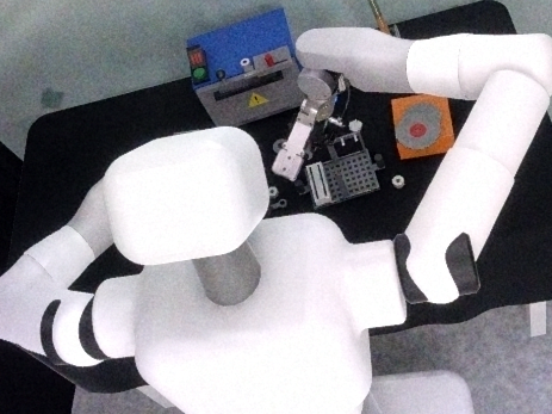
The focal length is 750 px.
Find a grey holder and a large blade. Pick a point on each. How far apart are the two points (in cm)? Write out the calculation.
Grey holder: at (322, 177), depth ≈ 154.0 cm
Large blade: at (403, 127), depth ≈ 151.1 cm
Gap in the image plane ≈ 19.3 cm
Depth gap = 154.0 − 151.1 = 2.9 cm
Distance = √(gap in the image plane² + depth gap²) = √(19.3² + 2.9²) = 19.5 cm
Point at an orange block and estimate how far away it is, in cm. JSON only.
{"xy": [402, 105], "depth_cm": 155.0}
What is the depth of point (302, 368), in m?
0.822
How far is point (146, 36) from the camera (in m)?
1.728
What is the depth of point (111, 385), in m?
1.742
